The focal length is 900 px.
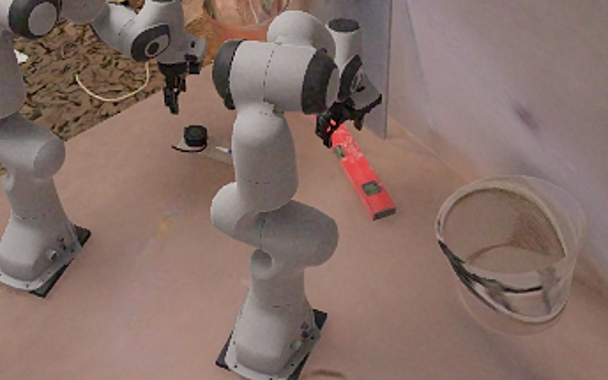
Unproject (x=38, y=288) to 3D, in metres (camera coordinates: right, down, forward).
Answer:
(-0.605, 0.226, 2.026)

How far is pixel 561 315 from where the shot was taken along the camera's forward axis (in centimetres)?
197.0

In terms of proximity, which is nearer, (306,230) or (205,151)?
(306,230)

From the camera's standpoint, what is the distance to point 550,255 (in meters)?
2.04

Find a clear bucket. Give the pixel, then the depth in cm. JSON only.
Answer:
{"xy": [522, 223], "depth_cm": 204.8}

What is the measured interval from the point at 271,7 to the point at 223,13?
5.63 inches

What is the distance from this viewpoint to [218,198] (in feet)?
5.60

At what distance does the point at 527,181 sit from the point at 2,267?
119.2cm

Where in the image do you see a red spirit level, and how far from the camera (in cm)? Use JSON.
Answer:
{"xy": [349, 159], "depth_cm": 227.2}

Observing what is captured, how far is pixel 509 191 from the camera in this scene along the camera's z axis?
2.01 metres

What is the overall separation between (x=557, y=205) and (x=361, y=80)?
19.46 inches

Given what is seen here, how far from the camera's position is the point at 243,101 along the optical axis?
1497 millimetres

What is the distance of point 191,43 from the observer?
6.994 ft

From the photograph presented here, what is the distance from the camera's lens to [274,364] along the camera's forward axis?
1848 millimetres

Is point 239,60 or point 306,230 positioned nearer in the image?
point 239,60

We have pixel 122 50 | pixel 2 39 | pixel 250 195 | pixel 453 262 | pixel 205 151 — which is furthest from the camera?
pixel 205 151

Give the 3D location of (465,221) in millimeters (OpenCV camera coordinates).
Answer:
(357, 70, 2026)

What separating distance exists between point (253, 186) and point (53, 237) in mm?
700

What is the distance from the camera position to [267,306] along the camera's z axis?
1831mm
